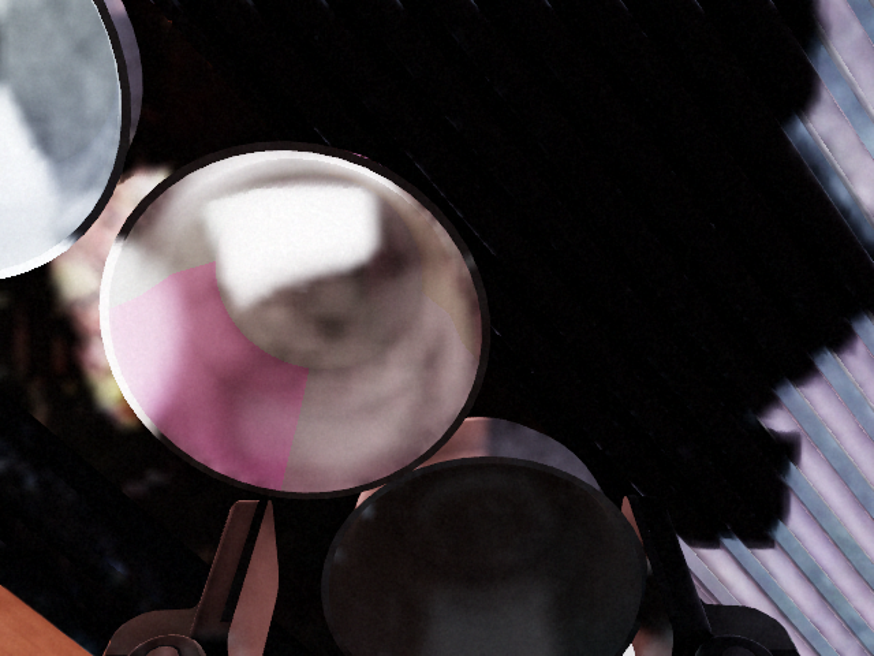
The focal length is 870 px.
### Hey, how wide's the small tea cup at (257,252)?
My estimate is 5.7 centimeters.

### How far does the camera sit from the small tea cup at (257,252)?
15.3 centimeters, roughly.

